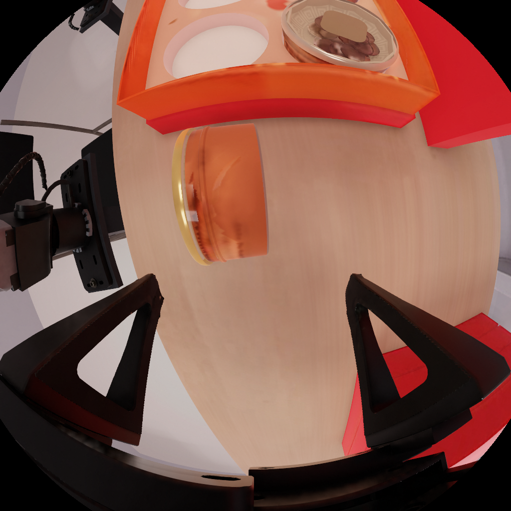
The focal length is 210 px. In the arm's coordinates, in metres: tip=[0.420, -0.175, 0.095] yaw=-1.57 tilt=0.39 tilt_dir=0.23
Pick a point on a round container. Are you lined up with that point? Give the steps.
Round container: at (193, 232)
Where the gripper would land: (261, 254)
Offset right in the image: about -0.039 m
Offset up in the image: about 0.020 m
Image right, in the arm's axes = (cos(yaw), sin(yaw)) = (cos(-1.57), sin(-1.57)) = (0.001, -1.000)
Image up, in the arm's axes = (-sin(yaw), cos(yaw)) = (1.000, 0.001)
Move = offset right * image right + offset up * image up = -0.039 * (0.001, -1.000) + 0.020 * (1.000, 0.001) = (0.020, 0.039) m
New position = tip + move = (0.420, -0.175) + (0.020, 0.039) = (0.440, -0.136) m
Length of the move = sqrt(0.020^2 + 0.039^2) = 0.044 m
Lined up (within 0.02 m)? 0.044 >= 0.02, so no
